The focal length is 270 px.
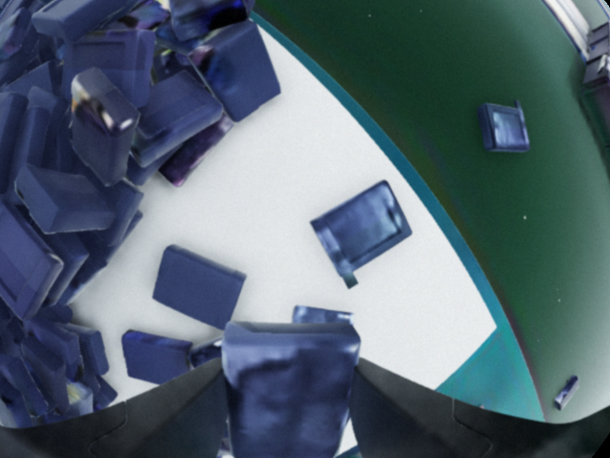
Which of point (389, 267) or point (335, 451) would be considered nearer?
point (335, 451)

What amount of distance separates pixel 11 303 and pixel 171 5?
0.498 ft

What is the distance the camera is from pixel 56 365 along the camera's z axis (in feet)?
0.29

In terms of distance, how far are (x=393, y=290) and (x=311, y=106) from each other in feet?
0.39

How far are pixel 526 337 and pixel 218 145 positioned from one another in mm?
309

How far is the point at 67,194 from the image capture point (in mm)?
81

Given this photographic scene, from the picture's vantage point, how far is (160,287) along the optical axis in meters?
0.13

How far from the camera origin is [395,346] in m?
0.16

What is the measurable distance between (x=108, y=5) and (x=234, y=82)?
73mm

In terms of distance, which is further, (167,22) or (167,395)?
(167,22)

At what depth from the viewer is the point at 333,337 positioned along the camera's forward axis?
6.1 cm

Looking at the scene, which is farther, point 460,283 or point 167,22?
point 460,283

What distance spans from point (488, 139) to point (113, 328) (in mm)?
293

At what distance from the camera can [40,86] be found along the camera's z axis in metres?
0.09

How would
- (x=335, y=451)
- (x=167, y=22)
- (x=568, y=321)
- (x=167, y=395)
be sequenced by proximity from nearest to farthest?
(x=167, y=395)
(x=335, y=451)
(x=167, y=22)
(x=568, y=321)

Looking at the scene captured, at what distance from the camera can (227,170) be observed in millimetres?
140

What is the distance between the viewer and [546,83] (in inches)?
6.60

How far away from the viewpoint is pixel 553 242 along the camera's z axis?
17.7 centimetres

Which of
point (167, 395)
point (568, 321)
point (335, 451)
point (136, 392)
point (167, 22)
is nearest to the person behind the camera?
point (167, 395)

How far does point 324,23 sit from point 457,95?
0.11 metres

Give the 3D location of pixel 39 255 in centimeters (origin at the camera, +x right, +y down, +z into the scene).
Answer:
(-11.0, 1.2, 7.1)

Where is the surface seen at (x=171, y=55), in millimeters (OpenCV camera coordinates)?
(-76, -101, 118)

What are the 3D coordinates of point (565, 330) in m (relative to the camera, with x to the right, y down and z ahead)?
(0.309, 0.121, 0.191)
